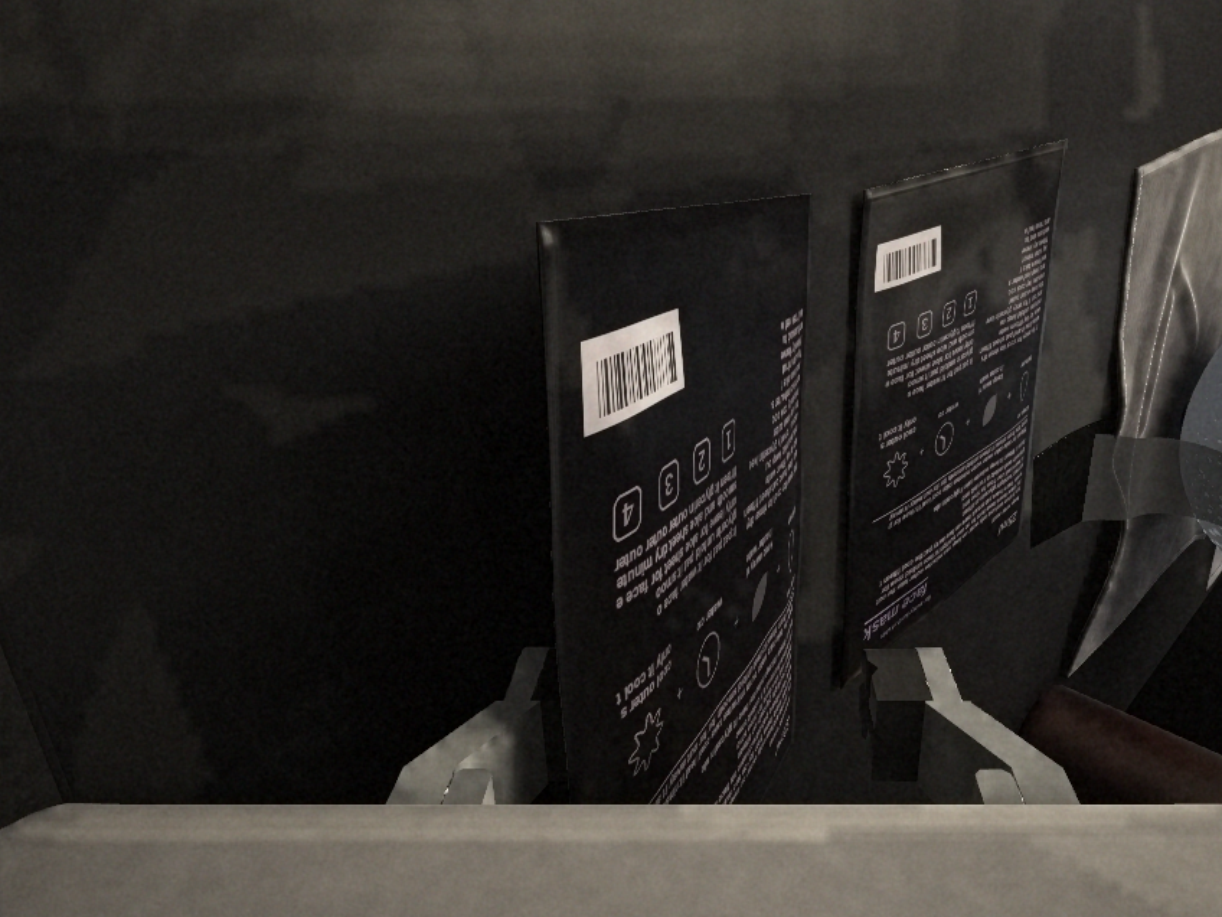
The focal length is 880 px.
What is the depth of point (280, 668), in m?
0.16
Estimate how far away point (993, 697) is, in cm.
44.7
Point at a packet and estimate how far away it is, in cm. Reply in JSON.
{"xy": [716, 591], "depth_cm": 19.3}
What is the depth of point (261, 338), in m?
0.14
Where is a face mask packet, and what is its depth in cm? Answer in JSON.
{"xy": [931, 323], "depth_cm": 29.1}
